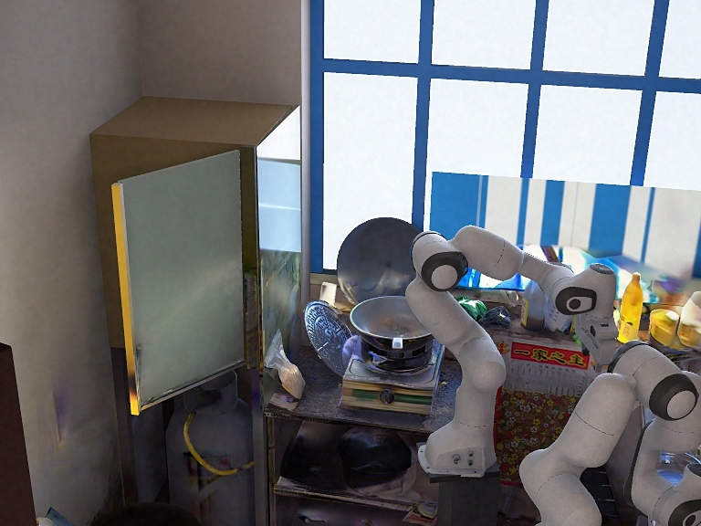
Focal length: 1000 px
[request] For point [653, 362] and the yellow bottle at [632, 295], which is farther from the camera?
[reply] The yellow bottle at [632, 295].
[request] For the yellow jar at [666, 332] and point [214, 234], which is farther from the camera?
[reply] The yellow jar at [666, 332].
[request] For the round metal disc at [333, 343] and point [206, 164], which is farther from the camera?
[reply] The round metal disc at [333, 343].
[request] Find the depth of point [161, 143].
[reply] About 2.87 metres.
